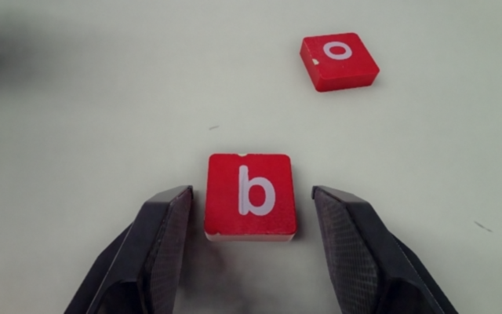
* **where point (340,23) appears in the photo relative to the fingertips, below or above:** above
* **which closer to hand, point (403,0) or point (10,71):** point (10,71)
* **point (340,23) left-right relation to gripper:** right
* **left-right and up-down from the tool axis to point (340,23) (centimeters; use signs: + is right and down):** [6, -6]
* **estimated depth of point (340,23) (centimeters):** 17
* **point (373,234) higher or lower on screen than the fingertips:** lower
